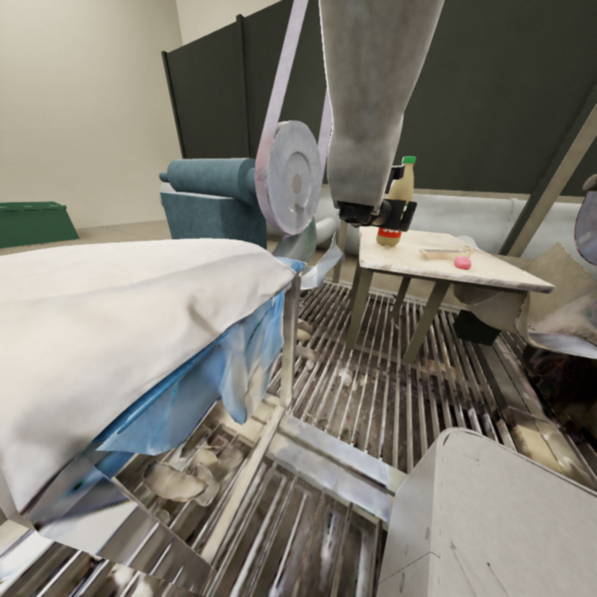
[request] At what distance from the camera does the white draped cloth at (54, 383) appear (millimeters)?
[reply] 107 mm
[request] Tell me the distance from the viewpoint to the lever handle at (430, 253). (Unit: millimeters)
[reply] 490 mm
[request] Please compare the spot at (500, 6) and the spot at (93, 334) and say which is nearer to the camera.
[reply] the spot at (93, 334)
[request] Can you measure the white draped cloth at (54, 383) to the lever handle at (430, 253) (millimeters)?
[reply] 616 mm
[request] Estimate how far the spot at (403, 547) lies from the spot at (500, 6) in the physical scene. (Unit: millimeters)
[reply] 1672 mm
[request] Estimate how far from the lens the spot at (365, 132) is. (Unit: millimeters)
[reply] 237 mm
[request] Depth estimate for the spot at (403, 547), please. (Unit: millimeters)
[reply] 232 mm
